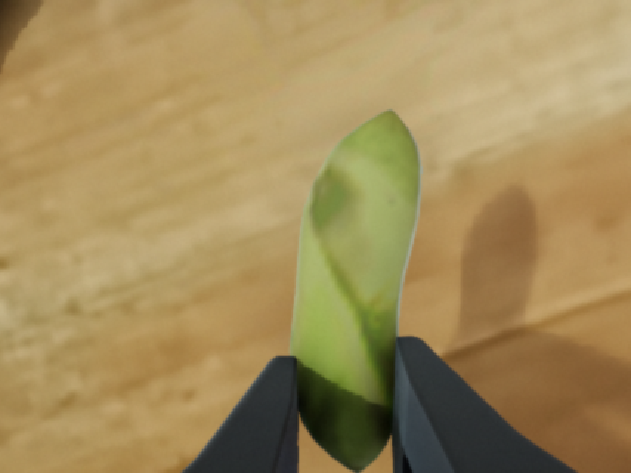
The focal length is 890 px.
What's the distance from my viewpoint to the green bean pod located at 336,359?
A. 1.5 cm B. 5.5 cm C. 2.9 cm D. 10.6 cm
D
What's the distance from my viewpoint to the spot at 470,3?
A. 28.8 cm B. 15.8 cm
B
What's the distance from my viewpoint to the spot at 433,433?
A. 7.8 cm B. 4.3 cm
A
